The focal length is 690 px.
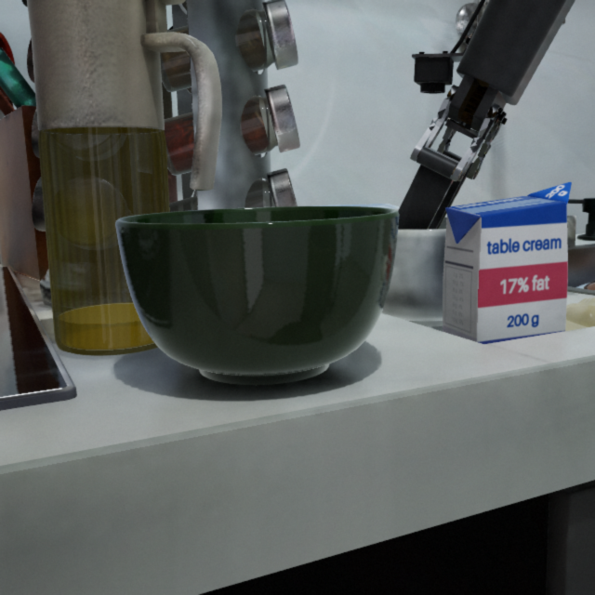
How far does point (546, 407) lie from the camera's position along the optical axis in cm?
31.3

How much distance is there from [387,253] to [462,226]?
134mm

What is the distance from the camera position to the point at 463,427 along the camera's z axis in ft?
0.96

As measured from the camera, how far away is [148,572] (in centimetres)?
24.2

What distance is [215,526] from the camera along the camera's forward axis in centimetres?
25.1

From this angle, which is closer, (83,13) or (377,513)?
(377,513)

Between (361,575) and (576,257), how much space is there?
57.8cm

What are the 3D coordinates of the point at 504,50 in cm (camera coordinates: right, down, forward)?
(12.6, -15.1, 42.3)

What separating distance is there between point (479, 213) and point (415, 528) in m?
0.18

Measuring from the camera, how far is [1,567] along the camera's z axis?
8.68 inches

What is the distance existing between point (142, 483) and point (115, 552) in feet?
0.08

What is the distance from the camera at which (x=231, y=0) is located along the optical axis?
1.542 ft

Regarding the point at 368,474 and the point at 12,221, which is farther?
the point at 12,221

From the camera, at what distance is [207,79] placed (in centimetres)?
32.5

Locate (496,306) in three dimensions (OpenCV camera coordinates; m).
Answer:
(0.115, 0.005, 0.398)

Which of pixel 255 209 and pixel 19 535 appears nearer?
pixel 19 535

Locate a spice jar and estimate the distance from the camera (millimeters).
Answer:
(257, 132), 488 millimeters

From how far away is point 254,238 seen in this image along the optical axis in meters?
0.25
